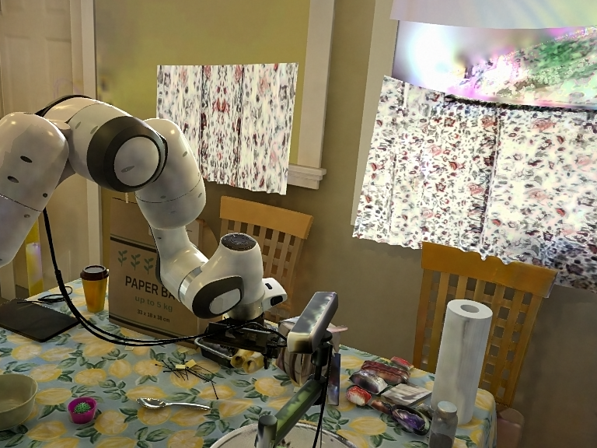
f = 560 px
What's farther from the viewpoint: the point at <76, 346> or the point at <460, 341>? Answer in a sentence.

From the camera's viewpoint, the farther of the point at <76, 346> and the point at <460, 341> is the point at <76, 346>.

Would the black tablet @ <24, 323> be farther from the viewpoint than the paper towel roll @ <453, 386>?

yes

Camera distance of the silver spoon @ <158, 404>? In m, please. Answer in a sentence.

In this image, the depth of the silver spoon @ <158, 404> is roughly 1.28 m.

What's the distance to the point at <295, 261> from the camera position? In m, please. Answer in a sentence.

The point at <295, 261> has a depth from the camera of 2.17 m.

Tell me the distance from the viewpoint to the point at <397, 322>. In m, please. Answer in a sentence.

The point at <397, 322> appears at a camera distance of 2.18 m.

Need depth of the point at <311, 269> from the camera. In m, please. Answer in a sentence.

From where the picture was taken, the point at <311, 269> is about 2.31 m away.

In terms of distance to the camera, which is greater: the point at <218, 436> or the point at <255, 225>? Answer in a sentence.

Between the point at <218, 436> and the point at <255, 225>, the object deeper in the scene is the point at <255, 225>.

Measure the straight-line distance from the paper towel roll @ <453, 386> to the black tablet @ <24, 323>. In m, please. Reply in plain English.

Straight-line distance, the paper towel roll @ <453, 386> to the black tablet @ <24, 323>: 1.17 m.

